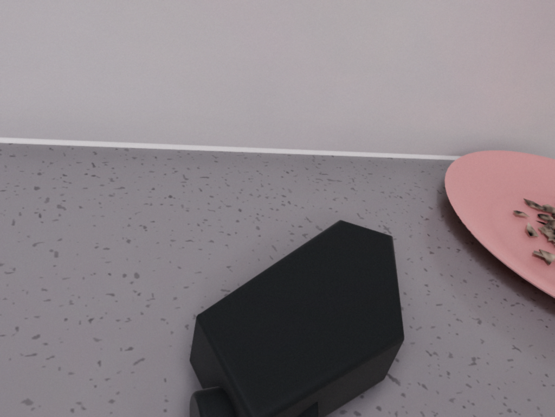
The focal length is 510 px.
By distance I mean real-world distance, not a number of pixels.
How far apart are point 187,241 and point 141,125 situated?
4.11 inches

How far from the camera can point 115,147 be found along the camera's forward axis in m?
0.342

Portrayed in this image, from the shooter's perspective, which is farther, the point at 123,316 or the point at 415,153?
the point at 415,153

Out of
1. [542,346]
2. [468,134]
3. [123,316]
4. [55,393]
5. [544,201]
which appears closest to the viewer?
[55,393]

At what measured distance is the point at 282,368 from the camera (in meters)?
0.182

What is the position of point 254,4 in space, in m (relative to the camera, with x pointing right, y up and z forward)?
(-0.014, 0.124, 0.314)

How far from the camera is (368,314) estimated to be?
21.3cm

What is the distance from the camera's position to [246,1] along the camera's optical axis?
0.311 metres

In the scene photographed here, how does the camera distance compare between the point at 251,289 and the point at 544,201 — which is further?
the point at 544,201

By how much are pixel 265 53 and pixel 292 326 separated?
0.200 meters

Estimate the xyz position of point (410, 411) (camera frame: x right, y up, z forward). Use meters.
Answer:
(0.056, -0.086, 0.218)

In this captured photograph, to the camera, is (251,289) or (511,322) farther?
(511,322)

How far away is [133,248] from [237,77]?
0.138 meters

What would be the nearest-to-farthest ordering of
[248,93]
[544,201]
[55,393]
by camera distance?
[55,393], [248,93], [544,201]

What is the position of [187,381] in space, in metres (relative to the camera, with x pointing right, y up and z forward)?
(-0.036, -0.070, 0.208)

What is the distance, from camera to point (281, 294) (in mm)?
213

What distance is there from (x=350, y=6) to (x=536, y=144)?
0.756ft

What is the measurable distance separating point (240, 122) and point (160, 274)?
5.68 inches

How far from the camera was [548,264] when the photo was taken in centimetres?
32.3

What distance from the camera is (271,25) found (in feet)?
1.064

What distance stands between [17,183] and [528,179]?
36.5 cm

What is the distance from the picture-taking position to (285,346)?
0.190 metres

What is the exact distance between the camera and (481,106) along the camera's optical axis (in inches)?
16.16
